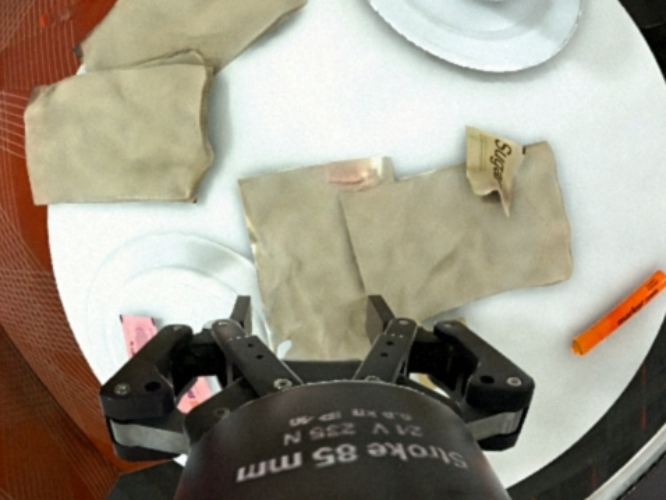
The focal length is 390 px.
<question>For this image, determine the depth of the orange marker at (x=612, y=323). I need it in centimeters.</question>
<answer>Roughly 28.7 cm from the viewpoint.</answer>
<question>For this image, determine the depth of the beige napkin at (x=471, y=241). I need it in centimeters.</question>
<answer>Roughly 27.5 cm from the viewpoint.</answer>
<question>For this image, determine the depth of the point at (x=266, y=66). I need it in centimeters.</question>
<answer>Roughly 24.4 cm from the viewpoint.</answer>
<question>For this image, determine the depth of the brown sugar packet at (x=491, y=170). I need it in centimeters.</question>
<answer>Roughly 25.4 cm from the viewpoint.</answer>
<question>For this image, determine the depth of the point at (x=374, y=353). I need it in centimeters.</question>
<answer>Roughly 12.9 cm from the viewpoint.</answer>
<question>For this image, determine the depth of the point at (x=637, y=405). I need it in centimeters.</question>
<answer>Roughly 128.1 cm from the viewpoint.</answer>
